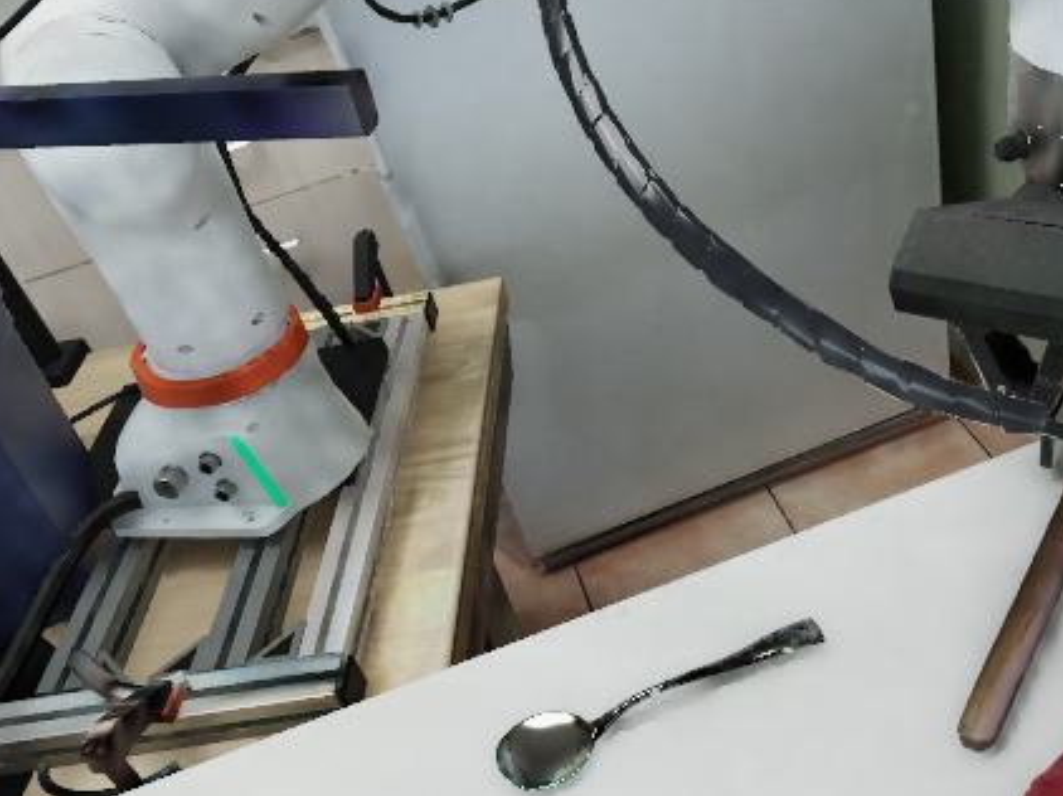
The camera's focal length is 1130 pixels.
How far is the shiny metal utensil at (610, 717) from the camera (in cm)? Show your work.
True size ≈ 15.8 cm
Opposite edges: (501, 772), (811, 617)
Apparent size = √((811 − 501)² + (772 − 617)²) = 347 px
Distance = focal length × true size ÷ apparent size = 1130 × 15.8 ÷ 347 = 51.5 cm
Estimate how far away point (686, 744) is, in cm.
49.5
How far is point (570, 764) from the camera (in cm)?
49.6
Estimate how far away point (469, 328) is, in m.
1.148
